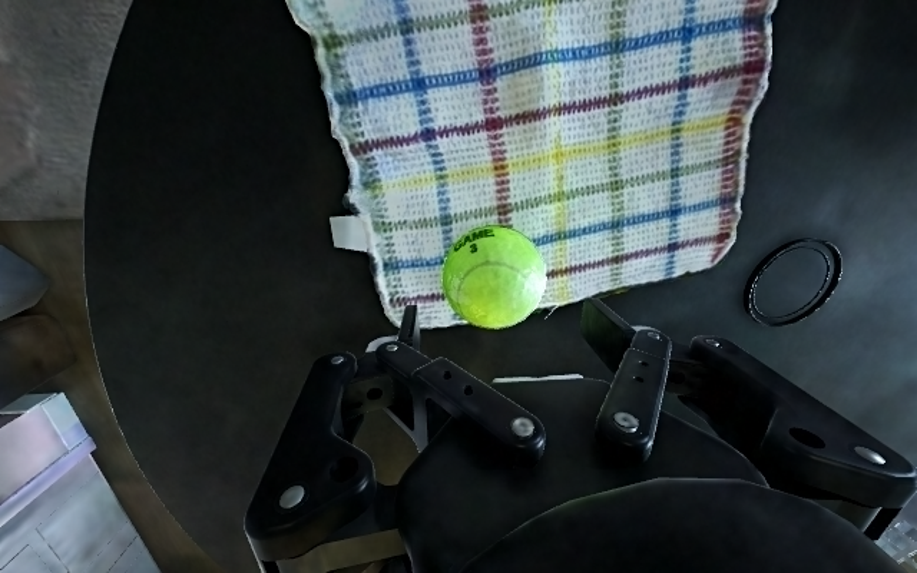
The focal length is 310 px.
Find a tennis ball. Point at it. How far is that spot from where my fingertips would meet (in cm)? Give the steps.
Where the fingertips would meet: pixel (496, 310), depth ~ 17.3 cm
Tennis ball: pixel (489, 264), depth ~ 17.4 cm
Ahead = object depth - fingertip depth = 17.4 - 17.3 = 0.1 cm
Right of the fingertips ~ -0.4 cm
Down from the fingertips ~ -2.6 cm
Distance = sqrt(ahead**2 + right**2 + down**2) = sqrt(0.1**2 + (-0.4)**2 + (-2.6)**2) = 2.6 cm
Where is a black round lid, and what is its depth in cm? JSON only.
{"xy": [803, 281], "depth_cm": 26.7}
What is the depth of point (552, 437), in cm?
7.8
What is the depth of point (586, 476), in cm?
6.8
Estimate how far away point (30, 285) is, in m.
0.90
